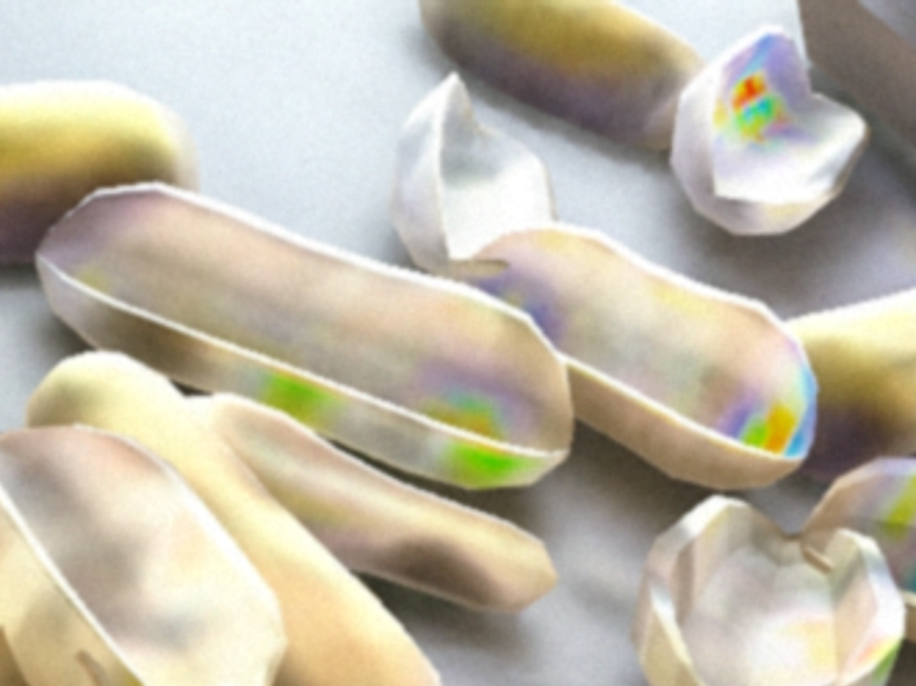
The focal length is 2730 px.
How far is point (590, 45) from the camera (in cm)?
26.8
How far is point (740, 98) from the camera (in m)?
0.281
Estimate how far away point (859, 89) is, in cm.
30.2
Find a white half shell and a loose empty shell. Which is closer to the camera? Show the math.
White half shell: pixel (762, 112), depth ≈ 28.6 cm
Loose empty shell: pixel (621, 325), depth ≈ 23.3 cm
Depths: 23.3 < 28.6
Closer: loose empty shell
